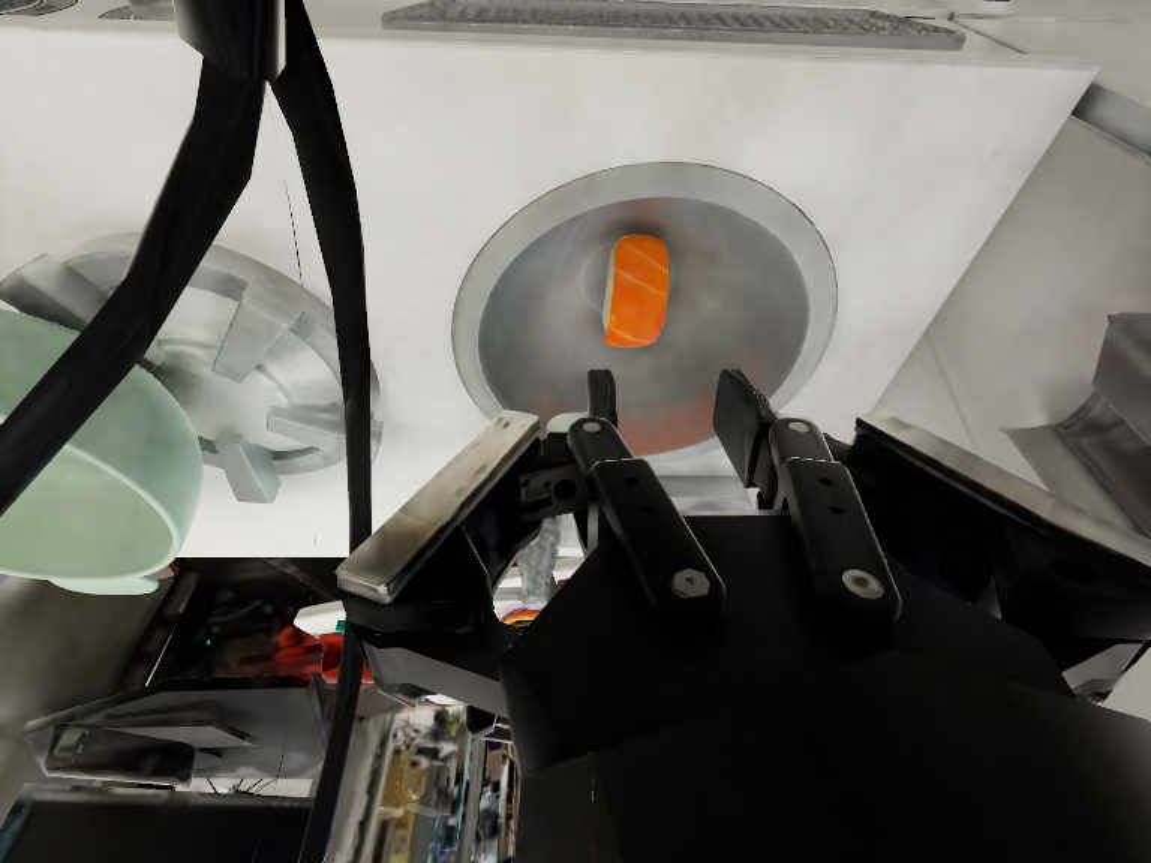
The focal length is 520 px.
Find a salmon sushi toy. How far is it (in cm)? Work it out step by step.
Pixel: (649, 292)
Edge pixels: (629, 347), (643, 235)
Size in pixels = sqrt((643 - 629)**2 + (347 - 235)**2) = 113 px
True size ~ 5.5 cm
Distance = focal length * true size / size in pixels = 520 * 5.5 / 113 = 25.3 cm
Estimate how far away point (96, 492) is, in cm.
23.0
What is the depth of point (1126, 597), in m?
0.080
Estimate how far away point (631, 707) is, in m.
0.067
